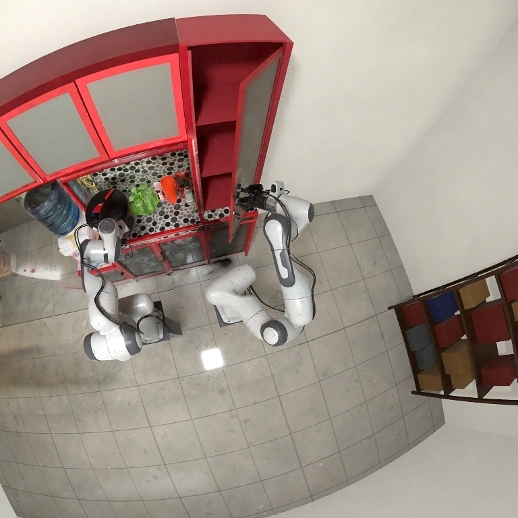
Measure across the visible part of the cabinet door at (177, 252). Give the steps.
Real size ≈ 34.2 cm
Edges: (161, 256), (204, 246)
Size in the image = √((204 - 161)² + (256 - 246)²) = 44 px
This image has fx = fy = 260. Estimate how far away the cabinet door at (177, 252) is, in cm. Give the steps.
Depth = focal length · real size / size in the image = 260 · 34.2 / 44 = 202.1 cm
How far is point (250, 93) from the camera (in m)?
0.645
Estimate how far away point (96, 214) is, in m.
1.256
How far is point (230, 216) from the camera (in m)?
1.268
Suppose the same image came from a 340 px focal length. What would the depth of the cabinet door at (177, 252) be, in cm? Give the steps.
Depth = focal length · real size / size in the image = 340 · 34.2 / 44 = 264.3 cm
